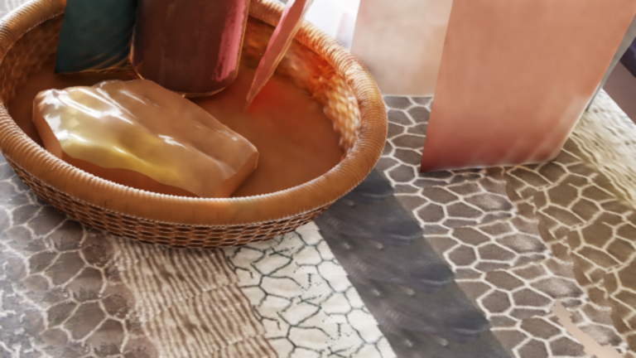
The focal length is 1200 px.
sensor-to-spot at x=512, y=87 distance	107.5 centimetres
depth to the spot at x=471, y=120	109.7 centimetres
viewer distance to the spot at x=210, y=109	115.1 centimetres
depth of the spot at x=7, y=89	109.9 centimetres
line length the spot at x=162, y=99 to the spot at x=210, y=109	7.2 centimetres
